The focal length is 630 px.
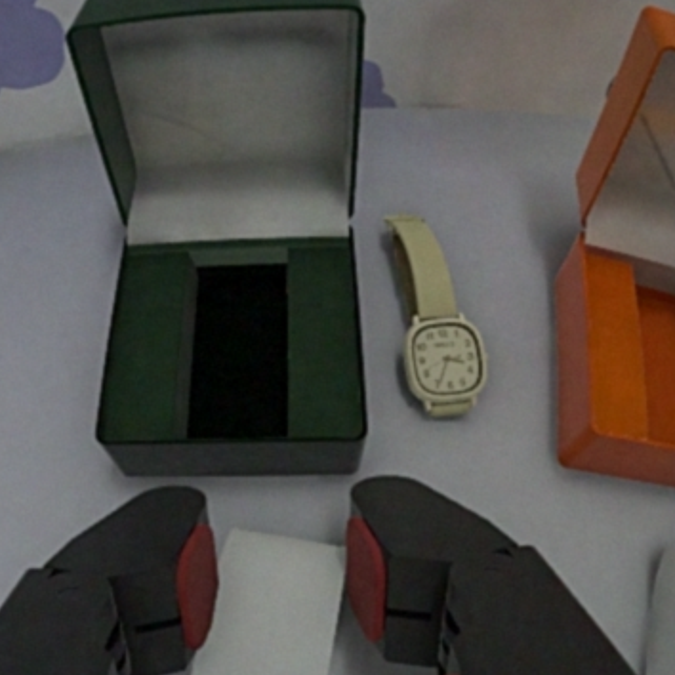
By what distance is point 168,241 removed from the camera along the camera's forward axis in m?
0.263

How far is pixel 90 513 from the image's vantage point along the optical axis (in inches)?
9.28

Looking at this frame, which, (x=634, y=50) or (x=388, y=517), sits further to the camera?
(x=634, y=50)

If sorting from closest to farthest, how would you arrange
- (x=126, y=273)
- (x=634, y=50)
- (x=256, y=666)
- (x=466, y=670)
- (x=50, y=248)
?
(x=466, y=670) < (x=256, y=666) < (x=634, y=50) < (x=126, y=273) < (x=50, y=248)

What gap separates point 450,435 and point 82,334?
6.87 inches

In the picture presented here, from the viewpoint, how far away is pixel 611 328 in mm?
255

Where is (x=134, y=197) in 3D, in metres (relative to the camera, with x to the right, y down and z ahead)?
(-0.090, -0.066, 0.272)

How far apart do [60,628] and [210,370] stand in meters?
0.157

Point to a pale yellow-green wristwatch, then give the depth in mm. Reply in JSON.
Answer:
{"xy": [437, 370], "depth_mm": 257}

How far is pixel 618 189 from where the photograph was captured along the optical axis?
28.6 centimetres

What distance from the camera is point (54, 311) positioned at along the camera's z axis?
28.8 cm

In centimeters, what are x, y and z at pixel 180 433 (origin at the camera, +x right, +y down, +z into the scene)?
(-6.1, 3.7, 23.8)

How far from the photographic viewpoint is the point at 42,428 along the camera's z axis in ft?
0.836

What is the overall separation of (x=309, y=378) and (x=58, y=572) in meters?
0.119

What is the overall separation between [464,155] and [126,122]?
191mm

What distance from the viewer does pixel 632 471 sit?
0.806 ft

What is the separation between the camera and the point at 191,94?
0.249 m

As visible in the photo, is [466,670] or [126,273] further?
[126,273]
